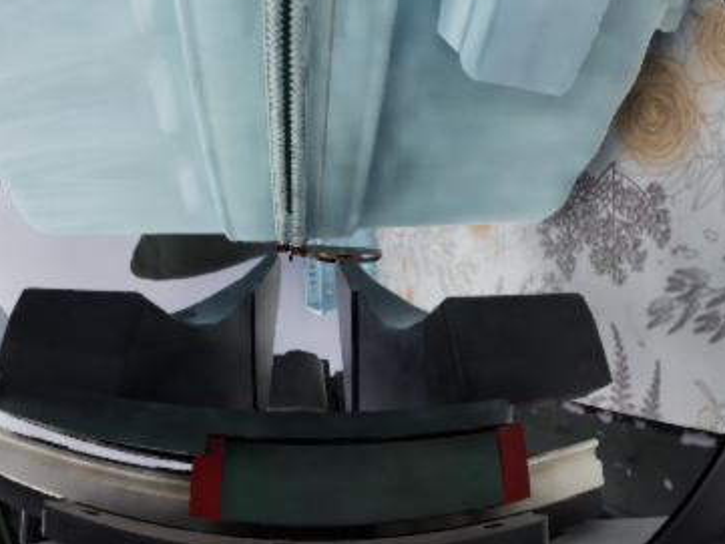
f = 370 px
Between point [599, 310] and point [239, 187], the nearer to the camera turns out to be point [239, 187].
Between point [551, 129] and point [55, 284], the nearer to the camera turns out to be point [551, 129].
Between point [396, 5] and point [621, 454], the nearer to the camera turns out to be point [396, 5].
In this image, the depth of point [213, 352] is roughly 6 cm.
Between point [55, 284] and point [599, 310], the distance is 93 cm.
